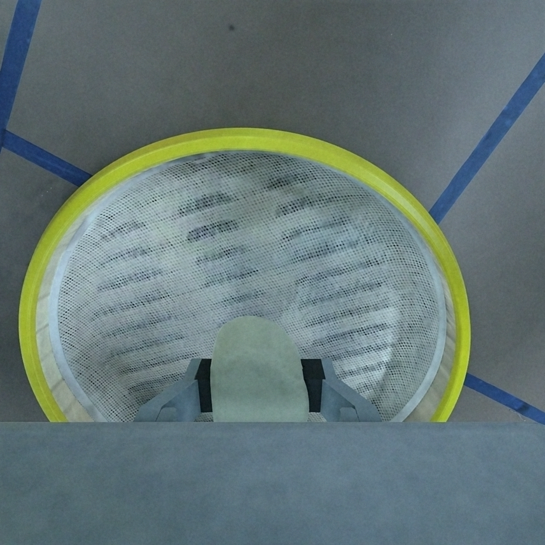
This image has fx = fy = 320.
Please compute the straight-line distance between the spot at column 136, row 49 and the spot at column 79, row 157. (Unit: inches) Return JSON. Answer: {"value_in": 2.6}
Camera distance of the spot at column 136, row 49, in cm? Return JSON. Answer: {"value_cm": 16.6}
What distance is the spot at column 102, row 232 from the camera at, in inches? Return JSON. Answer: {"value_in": 6.5}
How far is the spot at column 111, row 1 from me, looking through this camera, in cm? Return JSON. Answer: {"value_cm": 15.9}
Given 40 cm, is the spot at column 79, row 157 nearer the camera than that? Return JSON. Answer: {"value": true}
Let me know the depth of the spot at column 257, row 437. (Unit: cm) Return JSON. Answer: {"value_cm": 9.4}
